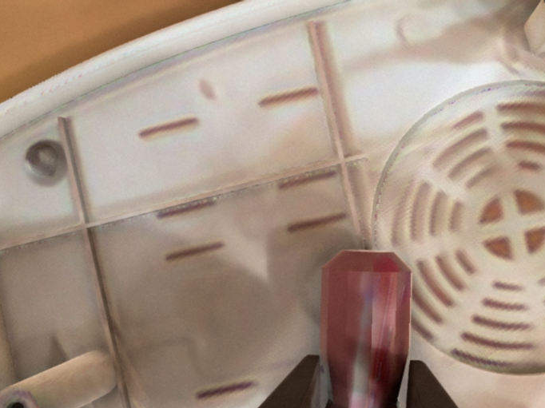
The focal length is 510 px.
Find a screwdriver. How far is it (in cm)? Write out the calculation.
Position in the image: (378, 362)
Edge pixels: (321, 354), (407, 356)
Apparent size = √((407 - 321)² + (356 - 354)²) = 86 px
Real size ≈ 1.9 cm
Distance from the camera = focal length · real size / apparent size = 510 · 1.9 / 86 = 11.3 cm
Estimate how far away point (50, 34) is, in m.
0.159
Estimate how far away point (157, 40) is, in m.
0.128
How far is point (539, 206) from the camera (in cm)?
13.1
